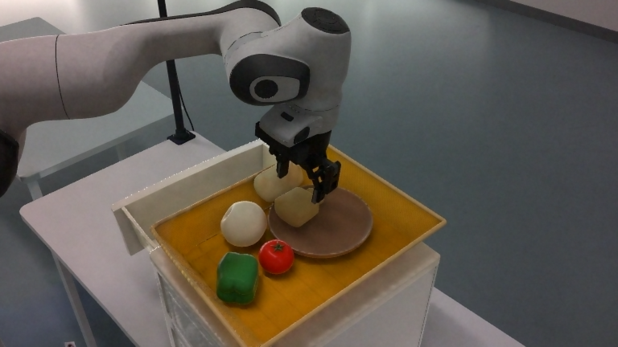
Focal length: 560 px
viewer distance to the surface at column 353, row 246:
98.2 centimeters
the surface at column 15, row 336 or the green vegetable at column 237, row 285 nearer camera:
the green vegetable at column 237, row 285
distance from camera to the red tomato at column 276, row 261:
93.2 centimeters
depth reading for the surface at column 180, row 139:
185.2 centimeters
the surface at column 278, row 128 depth value:
81.9 centimeters
the surface at column 401, row 244 distance from the red tomato at column 276, row 261:
24.5 centimeters
the surface at column 111, row 128 depth (from camera):
191.3 centimeters
